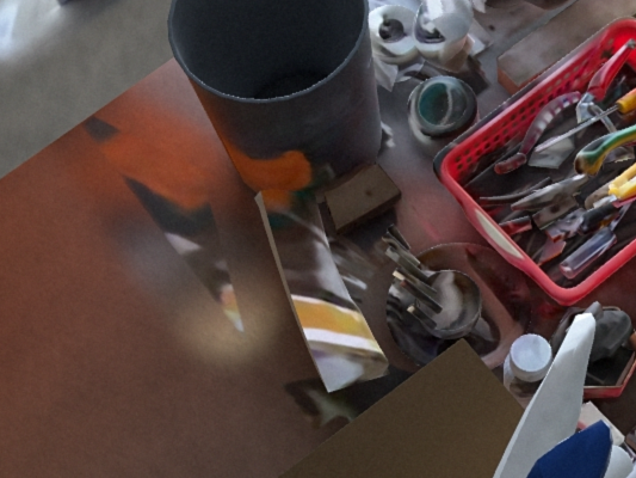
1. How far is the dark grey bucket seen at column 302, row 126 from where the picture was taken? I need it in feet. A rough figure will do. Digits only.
5
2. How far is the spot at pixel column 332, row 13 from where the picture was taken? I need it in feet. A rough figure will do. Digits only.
5
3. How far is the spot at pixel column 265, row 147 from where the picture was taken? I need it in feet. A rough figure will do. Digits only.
5
